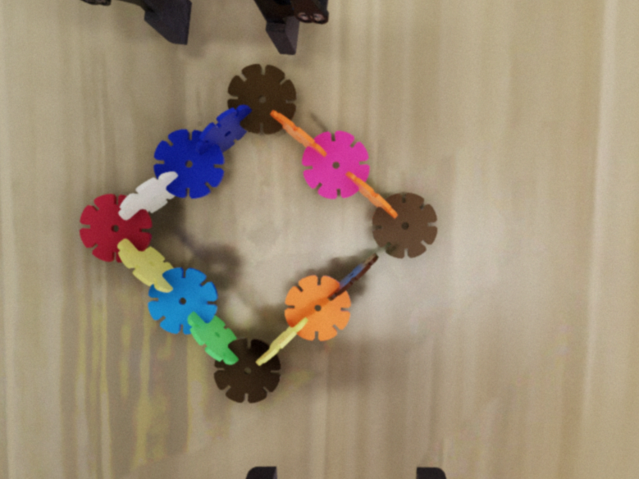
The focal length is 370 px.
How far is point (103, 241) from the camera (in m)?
0.175
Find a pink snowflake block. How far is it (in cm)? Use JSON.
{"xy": [348, 153], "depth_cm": 17.8}
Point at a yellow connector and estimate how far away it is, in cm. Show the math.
Location: (289, 335)
Opposite edges: (258, 364), (305, 317)
Size in pixels = √((305 − 258)² + (364 − 317)²) = 66 px
Physical size ≈ 3.1 cm
Depth = focal length × physical size ÷ size in pixels = 370 × 3.1 ÷ 66 = 17.4 cm
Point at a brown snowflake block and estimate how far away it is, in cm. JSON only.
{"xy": [278, 95], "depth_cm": 17.6}
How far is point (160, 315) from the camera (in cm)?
17.8
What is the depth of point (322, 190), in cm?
17.9
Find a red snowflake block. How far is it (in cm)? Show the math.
Location: (130, 229)
Opposite edges: (113, 259), (117, 205)
Size in pixels = √((117 − 113)² + (259 − 205)²) = 54 px
Physical size ≈ 2.6 cm
Depth = focal length × physical size ÷ size in pixels = 370 × 2.6 ÷ 54 = 17.8 cm
